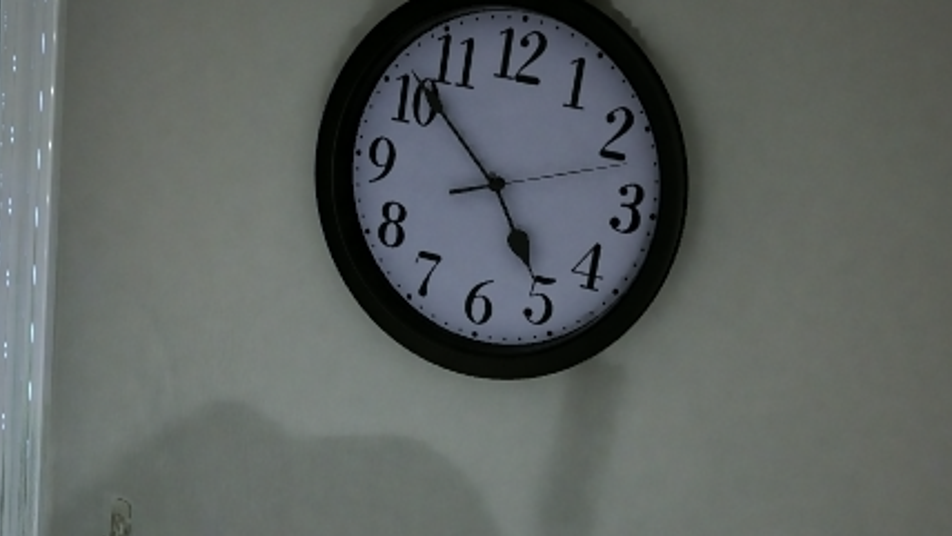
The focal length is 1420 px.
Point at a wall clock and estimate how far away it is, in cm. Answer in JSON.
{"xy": [526, 190], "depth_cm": 89.9}
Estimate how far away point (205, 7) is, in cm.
99.3
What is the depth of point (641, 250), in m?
0.874
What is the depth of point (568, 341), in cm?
89.5
